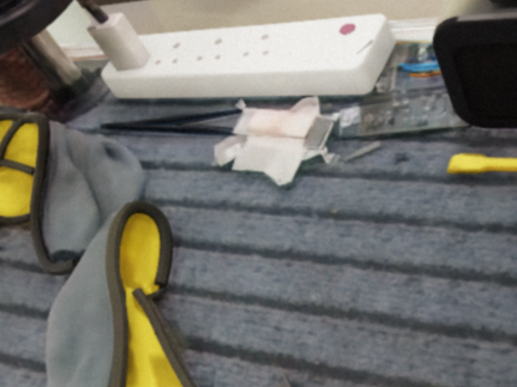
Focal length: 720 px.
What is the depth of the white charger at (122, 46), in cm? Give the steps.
True size ≈ 4.9 cm
Edge pixels: (105, 22), (138, 68)
Apparent size = √((138 − 105)² + (68 − 22)²) = 57 px
Depth = focal length × true size ÷ apparent size = 720 × 4.9 ÷ 57 = 61.9 cm
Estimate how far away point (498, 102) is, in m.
0.459
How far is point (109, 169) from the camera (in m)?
0.565
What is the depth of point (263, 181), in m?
0.525
